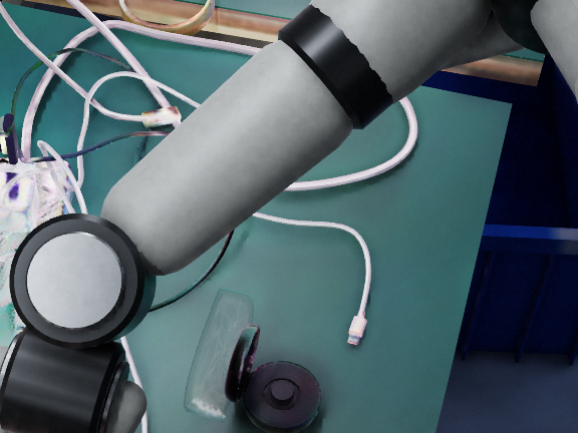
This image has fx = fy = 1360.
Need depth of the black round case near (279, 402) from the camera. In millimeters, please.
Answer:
Approx. 938 millimeters
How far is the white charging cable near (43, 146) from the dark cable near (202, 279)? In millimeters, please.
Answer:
Approx. 154 millimeters
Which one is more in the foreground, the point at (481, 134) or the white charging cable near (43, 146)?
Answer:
The white charging cable near (43, 146)
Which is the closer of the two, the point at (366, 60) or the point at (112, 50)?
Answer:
The point at (366, 60)
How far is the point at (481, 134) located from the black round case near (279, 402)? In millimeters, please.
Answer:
Approx. 319 millimeters
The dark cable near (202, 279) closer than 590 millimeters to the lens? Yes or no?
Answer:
No
